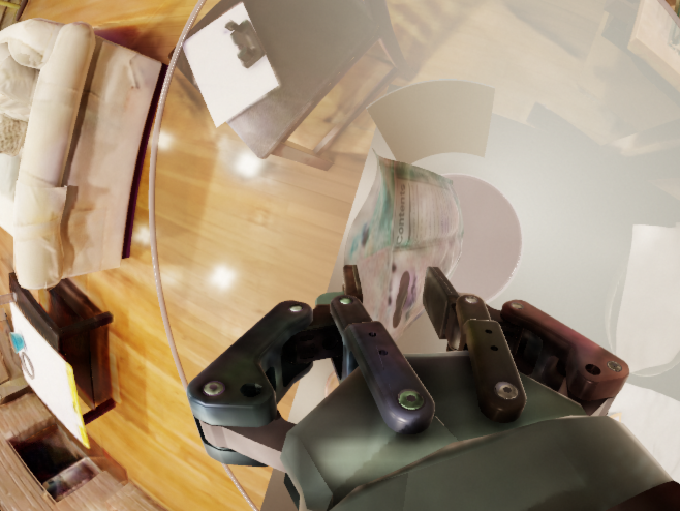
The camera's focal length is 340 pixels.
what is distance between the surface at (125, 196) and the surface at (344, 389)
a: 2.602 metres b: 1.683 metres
b
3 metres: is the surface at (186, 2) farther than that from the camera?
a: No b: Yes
a
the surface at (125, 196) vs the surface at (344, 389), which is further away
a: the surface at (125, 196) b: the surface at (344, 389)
a
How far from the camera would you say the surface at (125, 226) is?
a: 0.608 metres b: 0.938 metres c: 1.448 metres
c
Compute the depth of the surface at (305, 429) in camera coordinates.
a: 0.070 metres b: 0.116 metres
a
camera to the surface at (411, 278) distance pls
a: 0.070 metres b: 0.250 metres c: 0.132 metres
b
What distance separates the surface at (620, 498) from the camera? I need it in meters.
0.022 metres
